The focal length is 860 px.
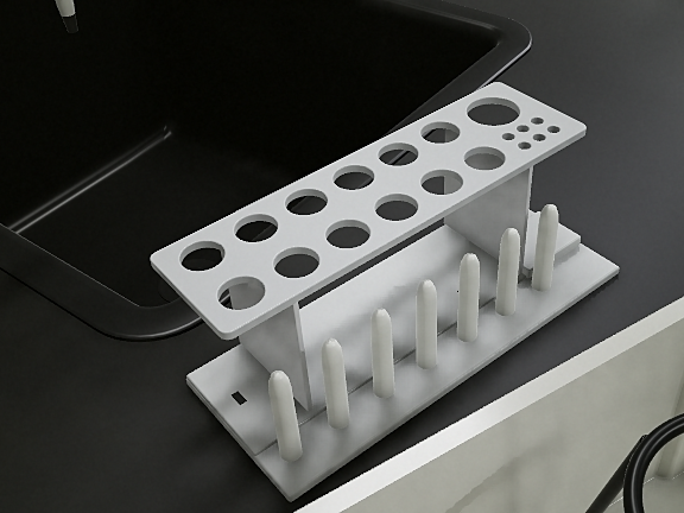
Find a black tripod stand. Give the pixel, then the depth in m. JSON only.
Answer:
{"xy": [633, 502], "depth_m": 0.257}

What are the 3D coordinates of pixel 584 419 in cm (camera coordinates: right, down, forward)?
(9.4, 6.3, 33.2)

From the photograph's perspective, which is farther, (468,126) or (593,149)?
(593,149)

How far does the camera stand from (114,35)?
1.032 m

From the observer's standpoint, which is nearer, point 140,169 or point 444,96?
point 444,96

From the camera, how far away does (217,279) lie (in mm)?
398

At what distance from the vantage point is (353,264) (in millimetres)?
402

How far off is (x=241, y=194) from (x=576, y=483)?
734 mm

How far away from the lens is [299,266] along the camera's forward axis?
0.539 m

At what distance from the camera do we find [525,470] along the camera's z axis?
1.082 feet

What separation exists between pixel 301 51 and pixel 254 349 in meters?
0.525

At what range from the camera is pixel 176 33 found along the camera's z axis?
104.0 cm

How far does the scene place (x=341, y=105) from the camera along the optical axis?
36.37 inches

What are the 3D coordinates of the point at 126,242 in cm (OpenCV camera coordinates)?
(-24.7, -1.6, 98.7)

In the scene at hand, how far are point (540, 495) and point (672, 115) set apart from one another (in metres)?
0.389

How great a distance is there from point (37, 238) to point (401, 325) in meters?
0.651

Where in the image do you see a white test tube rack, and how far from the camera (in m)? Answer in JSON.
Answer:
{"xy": [292, 372], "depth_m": 0.434}

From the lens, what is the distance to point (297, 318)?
39.9cm

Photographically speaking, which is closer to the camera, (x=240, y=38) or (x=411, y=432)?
(x=411, y=432)
